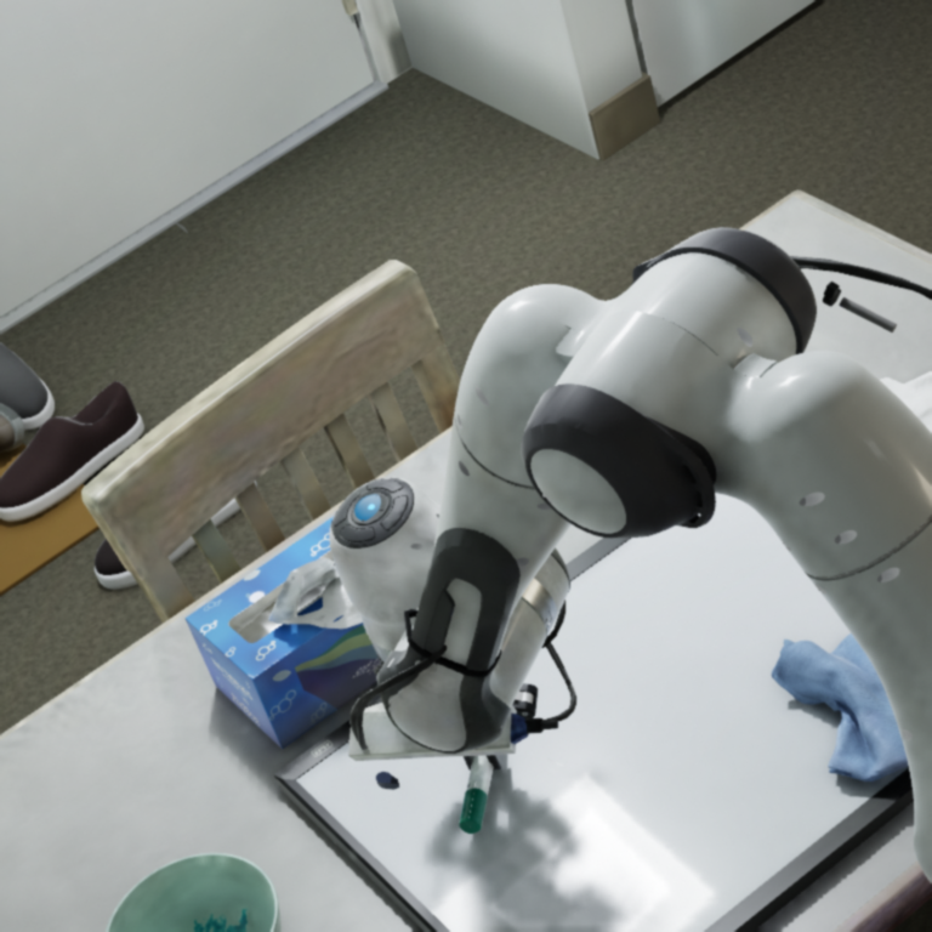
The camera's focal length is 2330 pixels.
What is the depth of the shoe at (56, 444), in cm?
369.5
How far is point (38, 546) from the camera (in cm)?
363.6
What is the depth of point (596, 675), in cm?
207.9
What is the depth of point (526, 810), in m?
1.983
